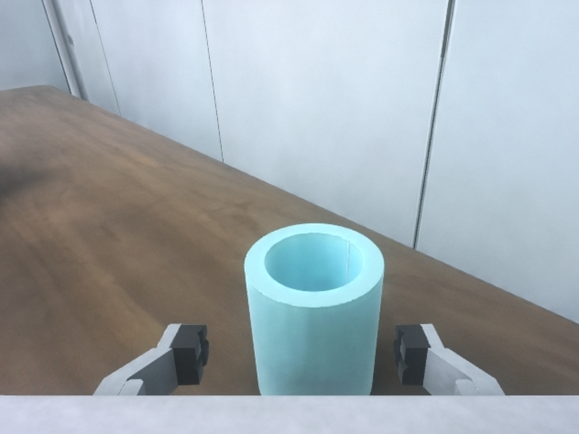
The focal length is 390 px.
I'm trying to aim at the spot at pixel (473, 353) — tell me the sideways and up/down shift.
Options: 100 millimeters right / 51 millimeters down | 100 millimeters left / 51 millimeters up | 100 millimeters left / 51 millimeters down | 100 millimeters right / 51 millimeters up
100 millimeters right / 51 millimeters down

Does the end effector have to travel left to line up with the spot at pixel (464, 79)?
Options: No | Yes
No

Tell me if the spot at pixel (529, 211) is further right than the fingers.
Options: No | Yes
Yes

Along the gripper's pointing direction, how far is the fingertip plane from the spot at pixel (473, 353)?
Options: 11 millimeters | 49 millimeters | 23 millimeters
49 millimeters

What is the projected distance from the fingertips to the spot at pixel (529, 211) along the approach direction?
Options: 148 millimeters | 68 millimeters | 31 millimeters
148 millimeters

